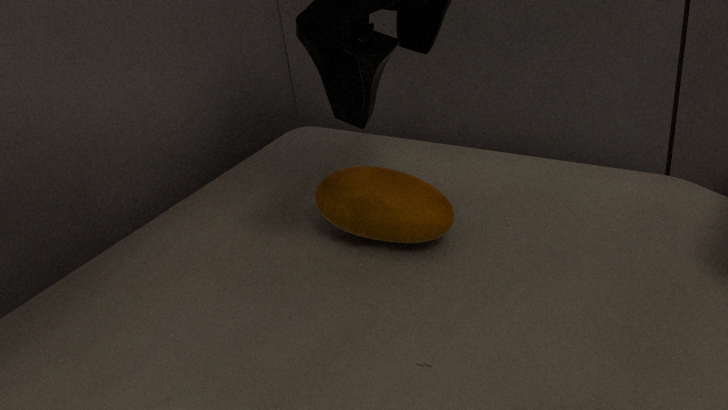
Report the longest visible dimension of the yellow mango. Measure in inches.
Answer:
Around 4.4 in
I'm curious how wide the yellow mango is. Measure in inches.
Answer:
Around 2.1 in
